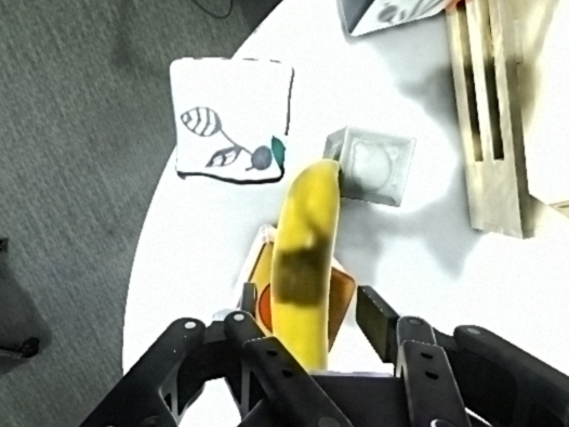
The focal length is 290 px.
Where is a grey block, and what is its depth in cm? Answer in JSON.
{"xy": [368, 164], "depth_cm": 22.2}
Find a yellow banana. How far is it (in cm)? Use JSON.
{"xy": [293, 315], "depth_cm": 16.9}
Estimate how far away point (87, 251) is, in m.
1.05
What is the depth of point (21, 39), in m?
0.96
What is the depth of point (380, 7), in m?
0.21
